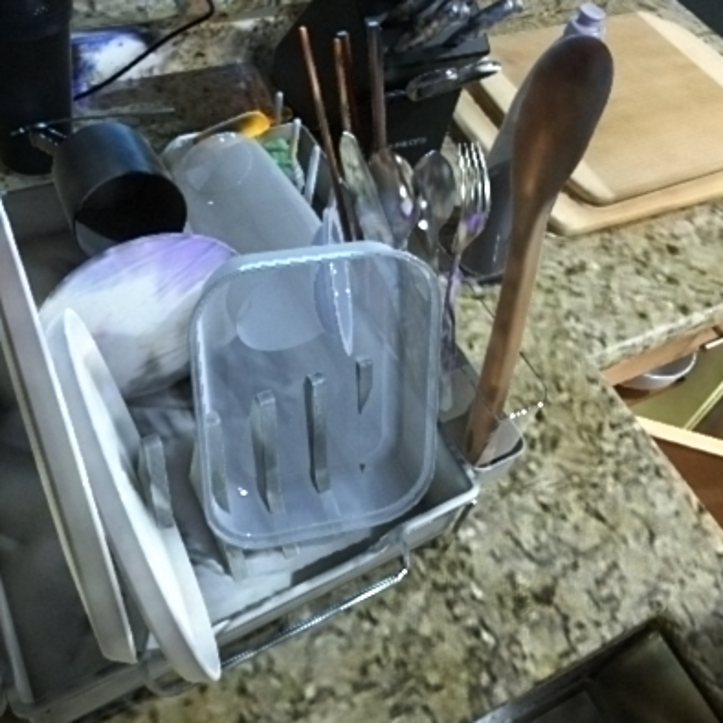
Of the wooden spoon at (560, 101) and the spot at pixel (314, 610), the one in front from the camera's view is the wooden spoon at (560, 101).
In the comparison between the clear plastic container at (254, 316) and the spot at pixel (65, 349), the closer to the camera is the spot at pixel (65, 349).
How much farther the spot at pixel (77, 61) is than the spot at pixel (142, 448) from the camera: 31.6 centimeters.
distance from the wooden spoon at (560, 101) to the spot at pixel (314, 610) is roughly 37.9 centimeters
From where the picture was taken, the spot at pixel (11, 155) is about 76.6 centimeters away.
